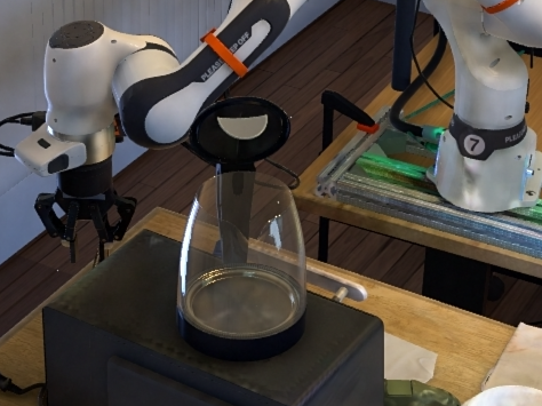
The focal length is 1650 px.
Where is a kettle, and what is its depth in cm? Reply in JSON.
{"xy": [245, 233], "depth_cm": 198.9}
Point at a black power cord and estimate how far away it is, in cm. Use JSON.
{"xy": [4, 381], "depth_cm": 214.2}
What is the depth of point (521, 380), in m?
2.217
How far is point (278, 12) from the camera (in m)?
2.084
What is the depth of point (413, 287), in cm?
397.0
